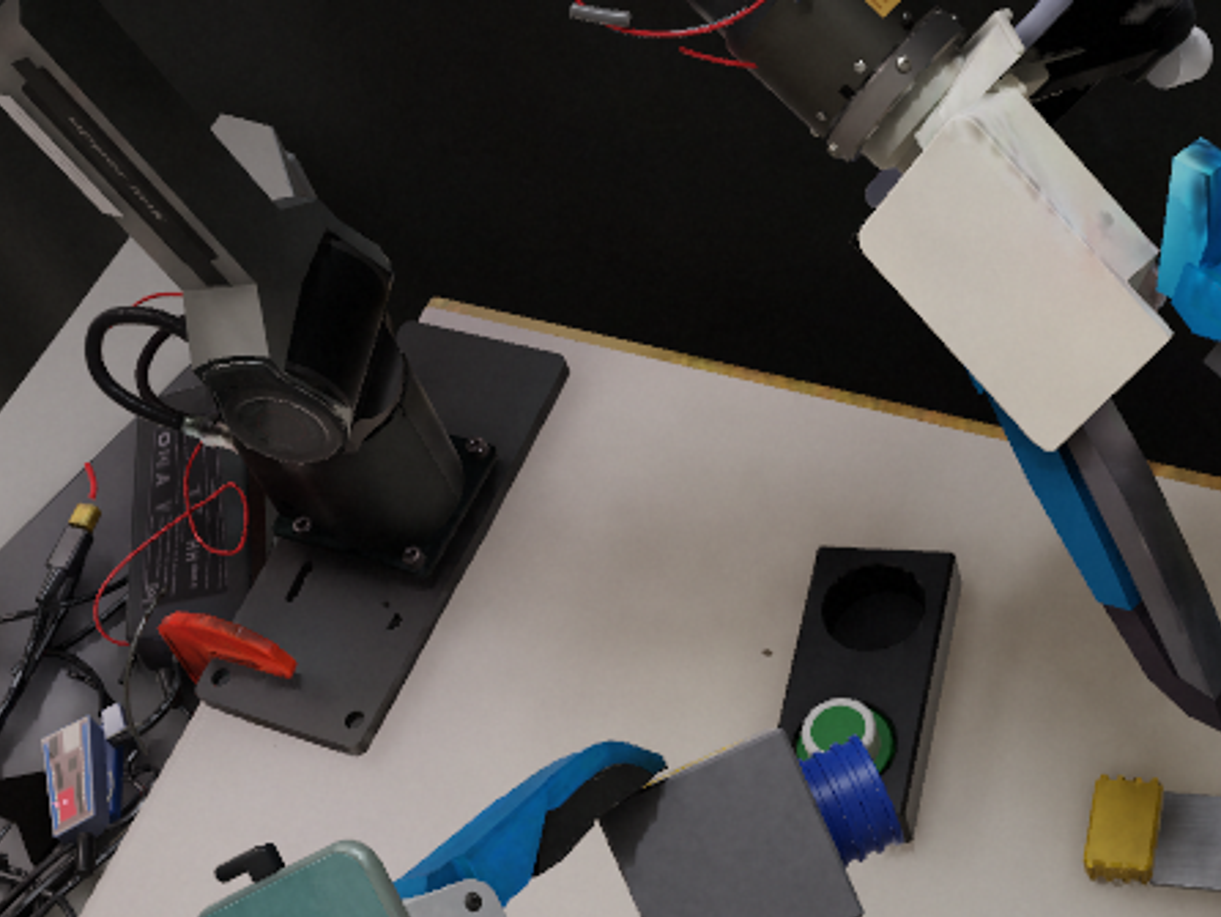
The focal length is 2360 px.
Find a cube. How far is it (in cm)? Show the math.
Location: (756, 890)
Edge pixels: (632, 903), (823, 819)
Apparent span = sqrt((823 - 632)^2 + (903 - 819)^2) = 209 px
Physical span ≈ 7.0 cm
Depth = focal length * physical span / apparent span = 2360 * 7.0 / 209 = 79.0 cm
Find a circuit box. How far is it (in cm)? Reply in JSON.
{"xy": [75, 808], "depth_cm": 120.1}
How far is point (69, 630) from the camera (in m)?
1.293
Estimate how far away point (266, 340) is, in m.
1.013
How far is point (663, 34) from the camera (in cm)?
77.3
